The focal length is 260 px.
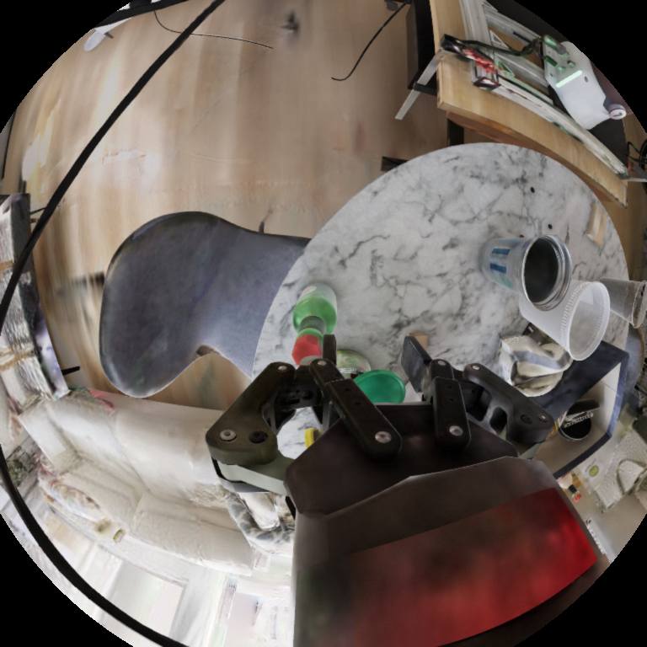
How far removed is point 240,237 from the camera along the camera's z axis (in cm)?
58.1

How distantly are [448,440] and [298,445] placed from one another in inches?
17.54

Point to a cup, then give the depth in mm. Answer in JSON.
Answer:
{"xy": [548, 256], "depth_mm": 245}

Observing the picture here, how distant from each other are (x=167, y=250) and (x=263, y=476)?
1.457ft

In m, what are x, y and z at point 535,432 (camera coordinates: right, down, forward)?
(0.084, 0.043, 0.071)

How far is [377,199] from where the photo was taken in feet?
1.03

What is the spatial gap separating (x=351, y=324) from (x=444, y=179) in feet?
0.84

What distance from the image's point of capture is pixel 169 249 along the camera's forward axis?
39.2 cm

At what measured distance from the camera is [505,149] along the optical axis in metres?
0.27

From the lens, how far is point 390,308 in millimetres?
366

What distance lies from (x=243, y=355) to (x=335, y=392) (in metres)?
0.69

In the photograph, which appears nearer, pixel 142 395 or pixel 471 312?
pixel 471 312

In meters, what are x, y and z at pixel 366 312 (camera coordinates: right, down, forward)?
(0.063, -0.015, 0.369)

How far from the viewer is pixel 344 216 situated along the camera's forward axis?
0.33 metres

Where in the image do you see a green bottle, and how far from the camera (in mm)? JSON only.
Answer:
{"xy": [320, 318], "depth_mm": 252}

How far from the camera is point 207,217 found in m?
0.44

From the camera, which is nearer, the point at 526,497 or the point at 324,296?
the point at 526,497

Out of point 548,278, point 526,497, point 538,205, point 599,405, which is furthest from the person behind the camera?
point 599,405

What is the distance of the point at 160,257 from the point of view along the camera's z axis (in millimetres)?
379
